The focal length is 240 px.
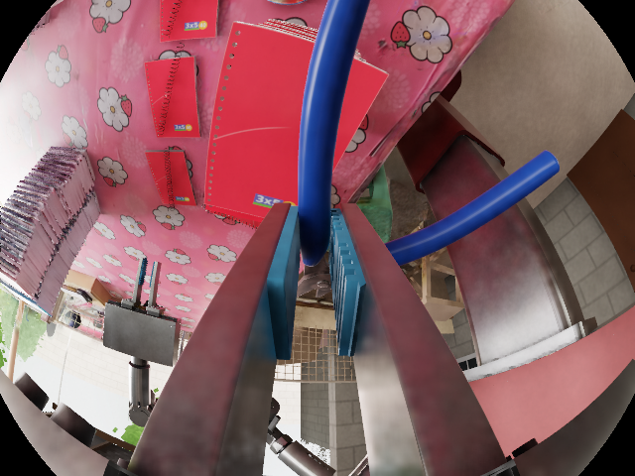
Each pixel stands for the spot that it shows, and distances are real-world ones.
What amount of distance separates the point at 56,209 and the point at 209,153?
0.41m

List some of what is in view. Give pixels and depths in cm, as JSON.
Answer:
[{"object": "blue handled cutters", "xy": [314, 188], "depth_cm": 6.5}, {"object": "red notebook", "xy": [185, 104], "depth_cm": 27.4}]

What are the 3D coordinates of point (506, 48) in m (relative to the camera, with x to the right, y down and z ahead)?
(0.945, -0.950, 0.681)

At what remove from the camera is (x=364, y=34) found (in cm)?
21.6

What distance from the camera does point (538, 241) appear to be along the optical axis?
179 millimetres

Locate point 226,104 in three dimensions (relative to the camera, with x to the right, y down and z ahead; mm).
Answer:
(-49, -72, 111)

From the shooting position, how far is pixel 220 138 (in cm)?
12.8

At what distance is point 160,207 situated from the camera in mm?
443

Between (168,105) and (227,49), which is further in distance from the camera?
(168,105)

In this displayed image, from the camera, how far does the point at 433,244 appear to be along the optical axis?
8.5 cm

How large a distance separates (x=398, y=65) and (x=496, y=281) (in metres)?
0.28

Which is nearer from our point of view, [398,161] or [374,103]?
[374,103]

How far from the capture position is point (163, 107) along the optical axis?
262mm

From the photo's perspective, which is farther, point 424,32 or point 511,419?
point 424,32

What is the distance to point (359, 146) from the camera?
0.35 meters

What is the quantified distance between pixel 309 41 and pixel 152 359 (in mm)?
467

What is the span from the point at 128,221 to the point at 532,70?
188.1 cm

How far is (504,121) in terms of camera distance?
102.4 cm
